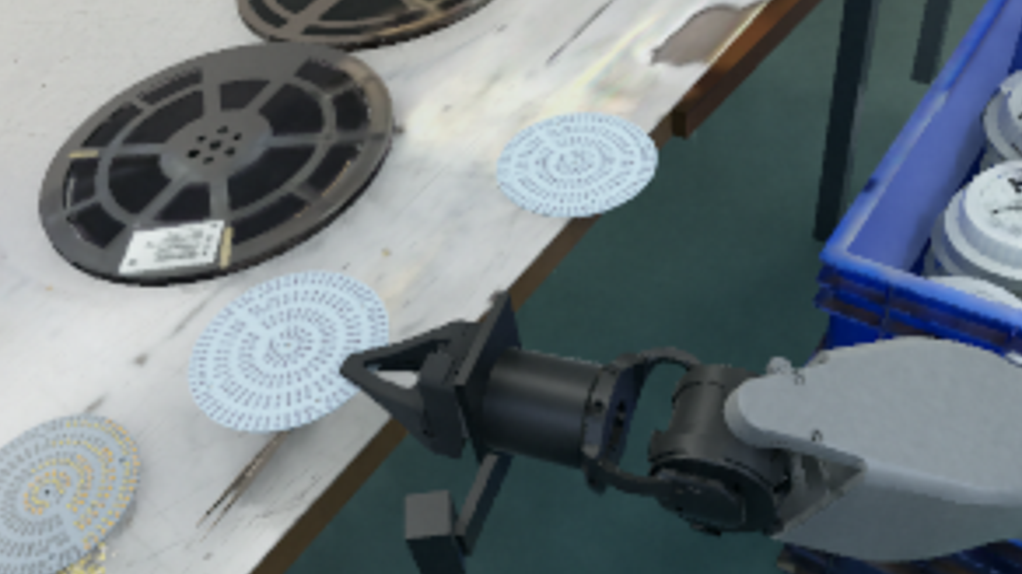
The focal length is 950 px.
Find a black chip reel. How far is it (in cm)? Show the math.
Location: (173, 162)
Opposite edges: (52, 246), (384, 80)
Size in pixels = √((384 − 52)² + (246 − 80)²) = 371 px
Actual size ≈ 32.4 cm
Depth = focal length × actual size / size in pixels = 950 × 32.4 / 371 = 83.0 cm
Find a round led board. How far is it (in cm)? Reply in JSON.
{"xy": [1, 540], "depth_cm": 61.0}
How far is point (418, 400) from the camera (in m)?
0.504
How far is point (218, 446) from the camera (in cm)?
63.5
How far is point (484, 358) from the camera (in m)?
0.490
